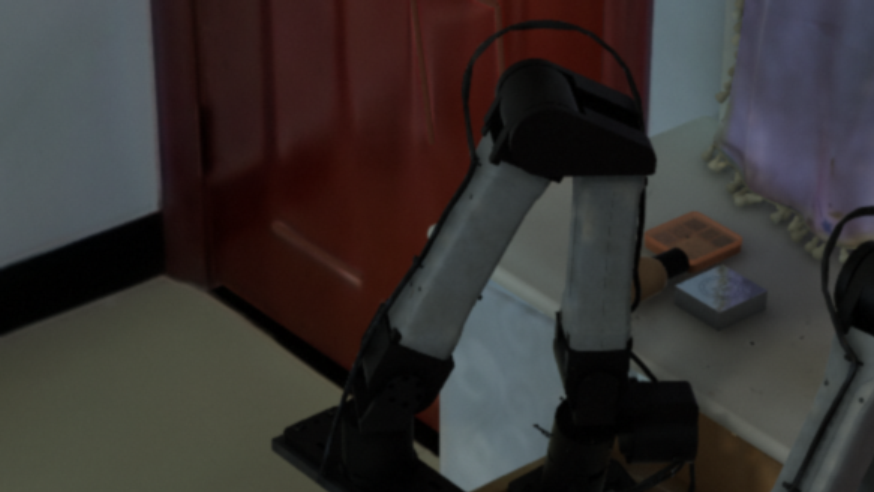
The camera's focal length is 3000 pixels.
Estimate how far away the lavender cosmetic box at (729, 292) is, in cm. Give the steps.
Physical size ≈ 7.2 cm
Edges: (686, 313), (753, 282)
Size in pixels = sqrt((753 - 686)^2 + (313 - 282)^2) = 74 px
Distance from the camera = focal length * physical size / size in pixels = 3000 * 7.2 / 74 = 291.9 cm
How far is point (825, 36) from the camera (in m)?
2.952
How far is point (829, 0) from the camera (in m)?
2.936
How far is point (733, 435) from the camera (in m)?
2.843
